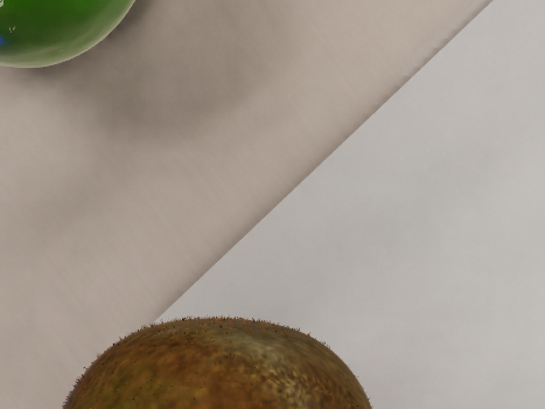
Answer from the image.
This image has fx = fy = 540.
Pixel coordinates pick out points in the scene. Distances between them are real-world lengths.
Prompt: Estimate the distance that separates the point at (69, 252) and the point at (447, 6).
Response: 15 centimetres.

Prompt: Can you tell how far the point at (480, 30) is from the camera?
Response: 18 centimetres.

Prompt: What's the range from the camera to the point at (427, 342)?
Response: 17 centimetres.

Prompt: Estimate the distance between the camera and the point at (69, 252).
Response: 18 centimetres.

